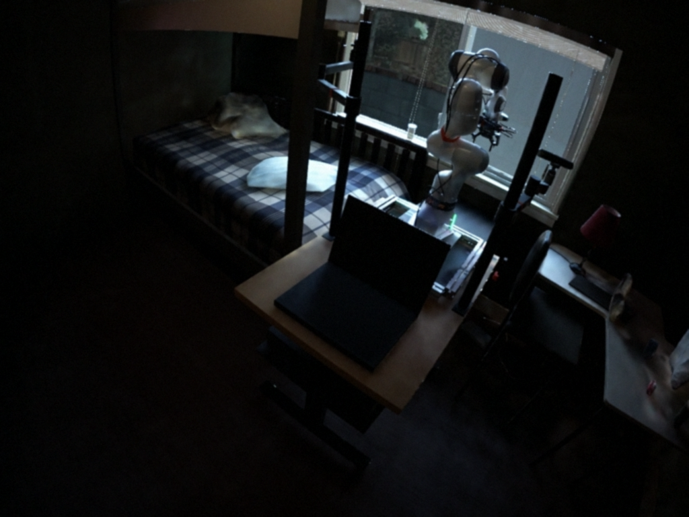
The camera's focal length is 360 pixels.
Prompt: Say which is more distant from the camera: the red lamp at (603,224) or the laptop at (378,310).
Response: red lamp

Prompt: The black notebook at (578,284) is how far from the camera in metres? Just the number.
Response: 1.45

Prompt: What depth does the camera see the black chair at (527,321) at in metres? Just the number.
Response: 1.34

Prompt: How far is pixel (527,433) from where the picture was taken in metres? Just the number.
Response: 1.59

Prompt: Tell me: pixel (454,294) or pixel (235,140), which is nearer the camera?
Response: pixel (454,294)

